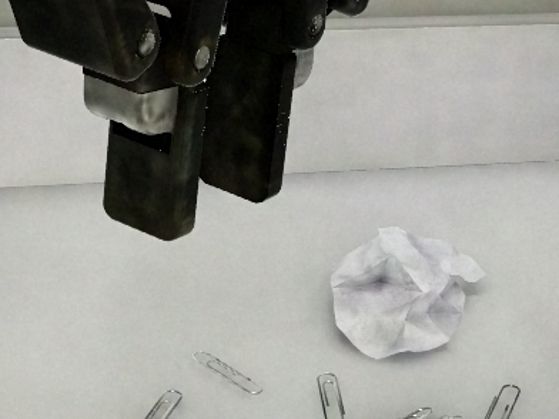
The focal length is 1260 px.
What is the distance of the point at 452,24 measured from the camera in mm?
821

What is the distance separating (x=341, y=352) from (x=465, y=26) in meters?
0.286

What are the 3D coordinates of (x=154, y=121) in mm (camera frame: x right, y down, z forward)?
(-26, -18, 262)

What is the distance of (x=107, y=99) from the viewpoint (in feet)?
0.857

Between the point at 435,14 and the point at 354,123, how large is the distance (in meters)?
0.092

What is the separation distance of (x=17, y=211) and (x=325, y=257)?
7.71 inches

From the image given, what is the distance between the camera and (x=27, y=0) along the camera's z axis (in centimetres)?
24.1

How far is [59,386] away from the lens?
0.594 m

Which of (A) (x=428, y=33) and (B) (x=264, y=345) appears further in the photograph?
(A) (x=428, y=33)

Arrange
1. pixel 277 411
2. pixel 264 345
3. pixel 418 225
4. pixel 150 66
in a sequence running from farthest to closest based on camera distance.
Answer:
1. pixel 418 225
2. pixel 264 345
3. pixel 277 411
4. pixel 150 66

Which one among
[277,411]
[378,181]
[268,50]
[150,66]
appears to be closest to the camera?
[150,66]

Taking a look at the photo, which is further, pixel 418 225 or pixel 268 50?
pixel 418 225

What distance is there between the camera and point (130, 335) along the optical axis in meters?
0.639

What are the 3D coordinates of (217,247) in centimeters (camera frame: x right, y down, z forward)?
(-3.6, 2.2, 73.5)

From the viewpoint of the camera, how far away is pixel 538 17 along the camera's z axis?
2.762ft

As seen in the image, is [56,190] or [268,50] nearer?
[268,50]

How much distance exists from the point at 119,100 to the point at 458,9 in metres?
0.612

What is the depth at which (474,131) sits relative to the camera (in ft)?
2.793

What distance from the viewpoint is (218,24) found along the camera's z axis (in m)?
0.260

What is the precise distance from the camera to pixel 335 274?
658mm

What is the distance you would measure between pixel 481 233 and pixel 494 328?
118 mm

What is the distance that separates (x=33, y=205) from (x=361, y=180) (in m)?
0.213

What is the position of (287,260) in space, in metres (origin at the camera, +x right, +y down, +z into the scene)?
(0.005, 0.029, 0.722)
